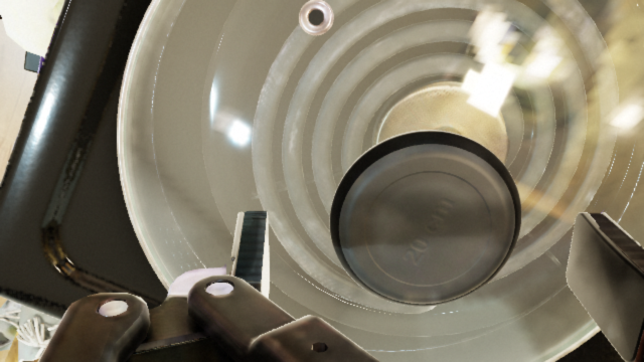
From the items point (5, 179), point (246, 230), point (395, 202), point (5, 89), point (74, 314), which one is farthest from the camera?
point (5, 89)

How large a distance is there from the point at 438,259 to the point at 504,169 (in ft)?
0.10

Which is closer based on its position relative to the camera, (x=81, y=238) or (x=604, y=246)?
(x=604, y=246)

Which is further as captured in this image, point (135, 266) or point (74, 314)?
point (135, 266)

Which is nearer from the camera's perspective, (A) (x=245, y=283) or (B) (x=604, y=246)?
(A) (x=245, y=283)

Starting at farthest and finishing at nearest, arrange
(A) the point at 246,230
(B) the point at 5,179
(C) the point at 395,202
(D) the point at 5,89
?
1. (D) the point at 5,89
2. (B) the point at 5,179
3. (C) the point at 395,202
4. (A) the point at 246,230

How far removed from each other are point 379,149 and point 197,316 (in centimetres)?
7.5

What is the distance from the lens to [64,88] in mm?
237

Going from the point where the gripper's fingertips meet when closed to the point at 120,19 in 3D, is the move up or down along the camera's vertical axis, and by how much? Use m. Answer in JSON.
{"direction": "up", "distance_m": 0.073}

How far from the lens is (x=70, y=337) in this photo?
100 millimetres

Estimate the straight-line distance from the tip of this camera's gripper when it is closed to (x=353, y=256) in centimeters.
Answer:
1.8

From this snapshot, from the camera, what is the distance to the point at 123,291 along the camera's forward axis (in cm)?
27.3

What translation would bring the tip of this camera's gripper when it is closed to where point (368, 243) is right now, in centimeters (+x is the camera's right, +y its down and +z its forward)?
(-1.2, 0.4, 0.0)

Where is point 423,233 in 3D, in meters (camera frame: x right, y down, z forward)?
(0.028, 0.015, 0.172)

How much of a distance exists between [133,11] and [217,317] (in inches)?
6.27

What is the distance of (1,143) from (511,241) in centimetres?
121.5

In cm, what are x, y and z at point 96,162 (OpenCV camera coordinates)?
(-9.2, -0.8, 25.4)

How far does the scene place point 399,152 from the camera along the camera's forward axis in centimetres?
16.6

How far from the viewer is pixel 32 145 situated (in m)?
0.24

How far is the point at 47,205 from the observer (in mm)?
254

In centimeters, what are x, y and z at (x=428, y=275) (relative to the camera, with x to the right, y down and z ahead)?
(3.0, 2.7, 17.7)

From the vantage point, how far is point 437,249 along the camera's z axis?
6.85 inches

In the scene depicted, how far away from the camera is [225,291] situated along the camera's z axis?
114mm

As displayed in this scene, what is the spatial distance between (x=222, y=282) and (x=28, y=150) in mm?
160

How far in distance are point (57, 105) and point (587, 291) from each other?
196 millimetres

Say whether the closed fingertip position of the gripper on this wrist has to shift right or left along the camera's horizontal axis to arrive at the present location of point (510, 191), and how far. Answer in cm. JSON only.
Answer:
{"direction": "right", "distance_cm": 2.6}

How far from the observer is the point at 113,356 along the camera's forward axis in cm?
9.8
